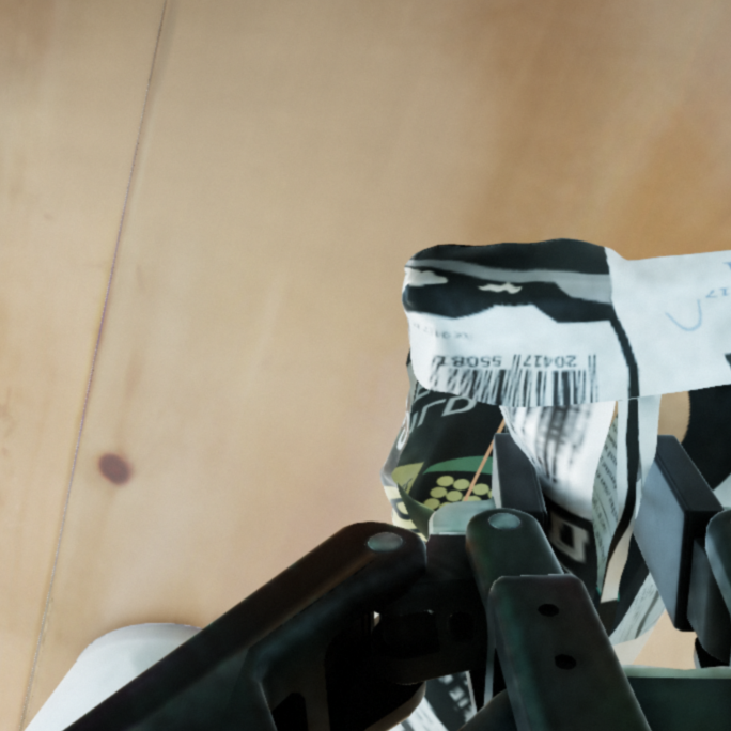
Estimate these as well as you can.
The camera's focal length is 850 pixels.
point (656, 634) sideways distance from gripper: right 8 cm
point (43, 141) sideways distance from gripper: left 20 cm
Tool tip up/down in camera frame to point (656, 634): down
